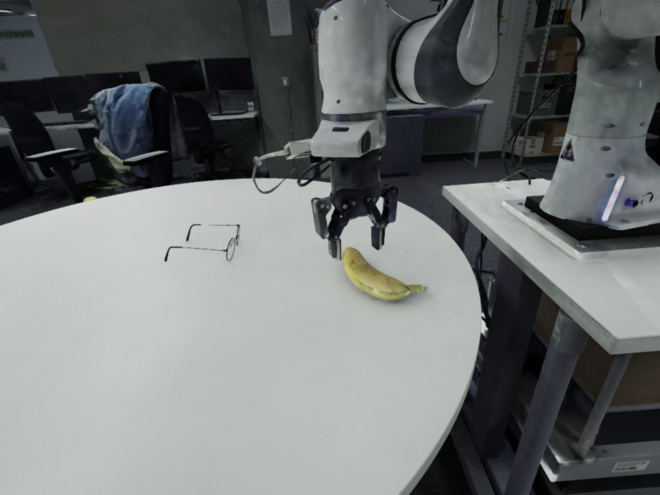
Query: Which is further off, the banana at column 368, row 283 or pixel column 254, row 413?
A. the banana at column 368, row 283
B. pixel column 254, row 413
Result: A
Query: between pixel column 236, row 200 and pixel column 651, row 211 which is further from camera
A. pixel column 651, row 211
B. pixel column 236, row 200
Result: B
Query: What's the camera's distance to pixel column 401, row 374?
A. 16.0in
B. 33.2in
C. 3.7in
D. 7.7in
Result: A
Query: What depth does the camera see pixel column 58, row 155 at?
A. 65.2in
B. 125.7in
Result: A
